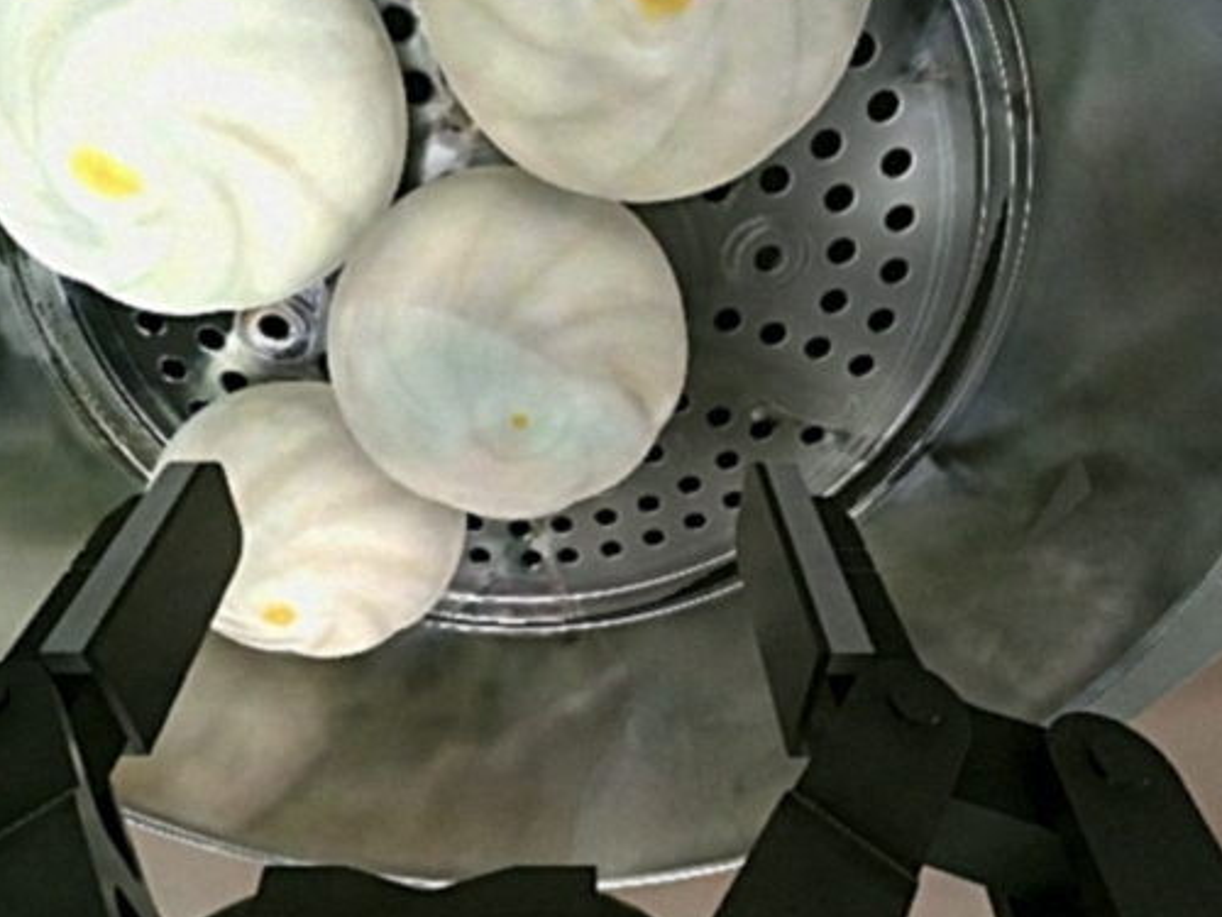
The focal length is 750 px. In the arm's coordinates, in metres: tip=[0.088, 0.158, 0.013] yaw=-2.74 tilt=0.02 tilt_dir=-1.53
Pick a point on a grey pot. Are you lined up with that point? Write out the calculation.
Grey pot: at (939, 387)
Spot straight below the gripper: (495, 421)
Offset right in the picture ≈ 0.113 m
Offset up in the picture ≈ -0.025 m (measured parallel to the ground, though from here the point appears above the landing spot)
Picture right, in the arm's axes = (cos(yaw), sin(yaw)) = (cos(-2.74), sin(-2.74)) = (-0.920, -0.391)
Picture up, in the arm's axes = (-sin(yaw), cos(yaw)) = (0.391, -0.920)
Move = offset right × picture right + offset up × picture up = 0.113 × (-0.920, -0.391) + (-0.025) × (0.391, -0.920) = (-0.114, -0.021) m
Target = tip + move = (0.088, 0.158) + (-0.114, -0.021) = (-0.026, 0.137) m
Length of the move = √((-0.114)² + (-0.021)²) = 0.116 m
Lined up (within 0.02 m)? 0.116 ≥ 0.02, so no
